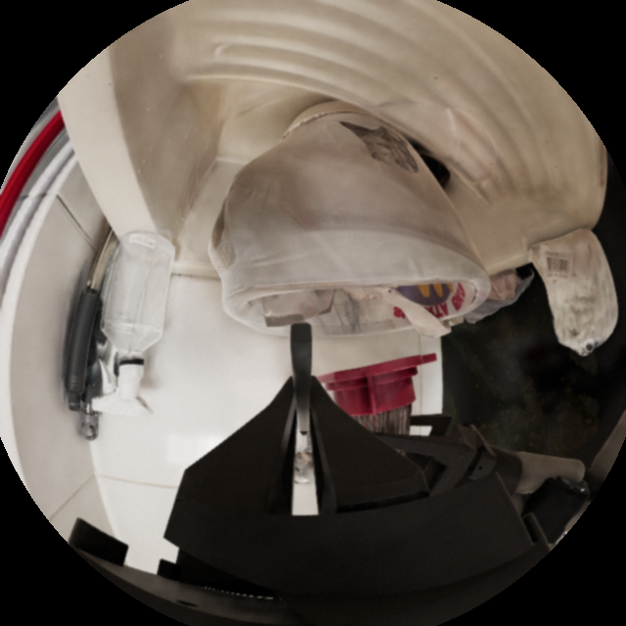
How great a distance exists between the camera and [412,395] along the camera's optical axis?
169mm

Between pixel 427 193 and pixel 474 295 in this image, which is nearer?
pixel 427 193

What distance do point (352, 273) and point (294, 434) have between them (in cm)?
8.0

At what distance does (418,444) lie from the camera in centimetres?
12.9

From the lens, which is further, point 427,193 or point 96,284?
point 96,284

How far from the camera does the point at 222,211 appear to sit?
0.151m

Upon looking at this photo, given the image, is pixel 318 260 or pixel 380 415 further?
pixel 380 415

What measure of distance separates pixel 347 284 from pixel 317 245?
28mm

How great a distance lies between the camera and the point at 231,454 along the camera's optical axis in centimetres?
4.4

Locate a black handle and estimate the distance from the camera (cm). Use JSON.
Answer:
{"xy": [76, 355], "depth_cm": 16.1}

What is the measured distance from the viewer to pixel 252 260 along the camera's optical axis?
13.8 cm

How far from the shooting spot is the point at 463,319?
417 millimetres

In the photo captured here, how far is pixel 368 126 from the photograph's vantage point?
16.4 cm

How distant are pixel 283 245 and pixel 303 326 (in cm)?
6.9

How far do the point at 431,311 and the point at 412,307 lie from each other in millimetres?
50

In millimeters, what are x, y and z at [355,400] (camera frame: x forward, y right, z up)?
(165, 32, -66)

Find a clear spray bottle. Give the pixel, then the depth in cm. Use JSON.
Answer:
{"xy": [127, 333], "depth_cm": 17.8}

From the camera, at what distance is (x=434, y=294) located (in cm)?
26.3

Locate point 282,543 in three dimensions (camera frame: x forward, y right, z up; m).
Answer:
(0.025, -0.005, -0.039)
